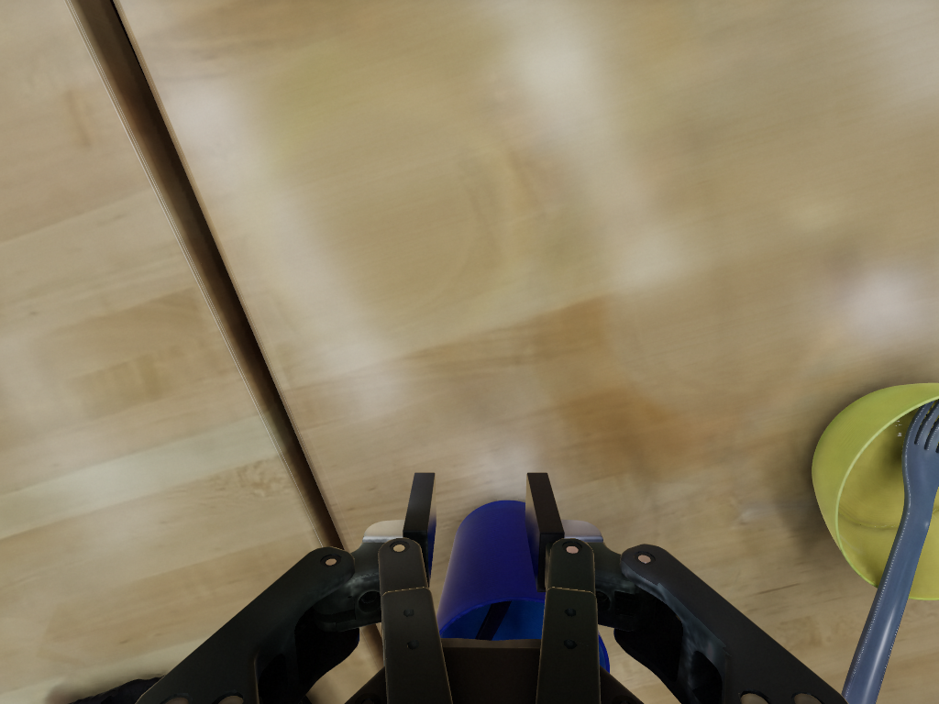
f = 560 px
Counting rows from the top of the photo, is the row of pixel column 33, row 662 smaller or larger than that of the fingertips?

larger

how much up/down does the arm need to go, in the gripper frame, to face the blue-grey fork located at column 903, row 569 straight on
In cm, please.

8.2 centimeters down

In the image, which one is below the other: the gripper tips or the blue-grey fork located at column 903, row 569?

the blue-grey fork located at column 903, row 569

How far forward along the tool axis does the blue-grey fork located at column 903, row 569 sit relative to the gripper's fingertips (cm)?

6.6 centimeters

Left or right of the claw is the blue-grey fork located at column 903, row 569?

right

